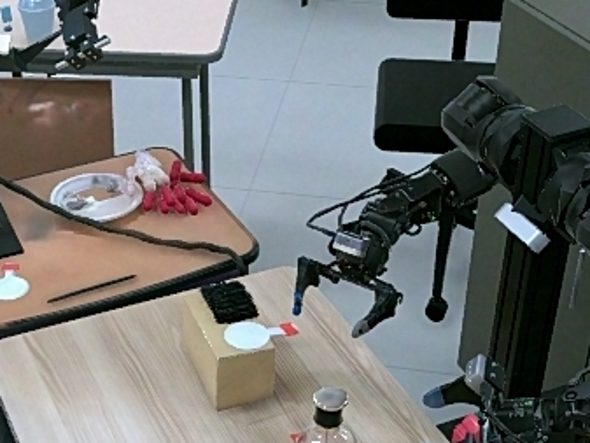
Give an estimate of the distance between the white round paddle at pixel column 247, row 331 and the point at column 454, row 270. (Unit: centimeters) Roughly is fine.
170 cm
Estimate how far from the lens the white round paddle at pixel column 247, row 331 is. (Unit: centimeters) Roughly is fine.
186 cm
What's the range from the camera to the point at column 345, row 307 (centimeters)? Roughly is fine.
332 cm
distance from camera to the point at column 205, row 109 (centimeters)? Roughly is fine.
338 cm
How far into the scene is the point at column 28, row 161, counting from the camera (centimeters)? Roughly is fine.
293 cm
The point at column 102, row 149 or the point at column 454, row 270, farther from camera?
the point at column 454, row 270
